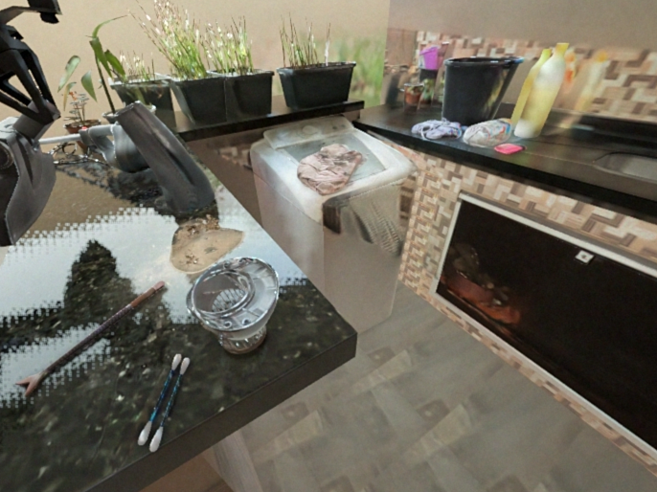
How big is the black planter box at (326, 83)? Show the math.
True size ≈ 31.8 cm
Edges: (282, 89), (351, 81)
Apparent size = sqrt((351 - 282)^2 + (89 - 81)^2) = 69 px
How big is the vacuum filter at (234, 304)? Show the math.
True size ≈ 8.5 cm
Edges: (209, 331), (272, 267)
Apparent size = sqrt((272 - 209)^2 + (331 - 267)^2) = 90 px
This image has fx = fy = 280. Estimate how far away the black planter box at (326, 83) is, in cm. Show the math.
Distance from the camera = focal length * true size / apparent size = 280 * 31.8 / 69 = 129.0 cm
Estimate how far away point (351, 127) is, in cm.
126.3
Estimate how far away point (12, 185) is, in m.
0.351
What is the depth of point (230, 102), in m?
1.221
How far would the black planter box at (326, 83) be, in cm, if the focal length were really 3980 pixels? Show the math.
Distance from the camera = focal length * true size / apparent size = 3980 * 31.8 / 69 = 1834.3 cm
